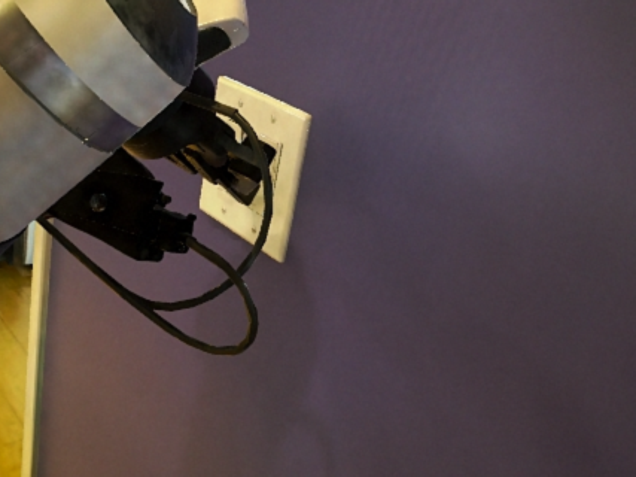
Measure how far the surface at [632, 72] and the surface at [194, 169] are from each other. Answer in a sentence. Going straight from the surface at [632, 72] to the surface at [194, 169] covers 304 mm.
Could you figure out which of the surface at [106, 27] and the surface at [146, 151] is farther away? Answer in a sentence. Of the surface at [106, 27] and the surface at [146, 151], the one with the larger depth is the surface at [146, 151].
What is the depth value of the surface at [583, 130]? Answer in a sentence. The estimated depth of the surface at [583, 130] from the camera is 399 mm.
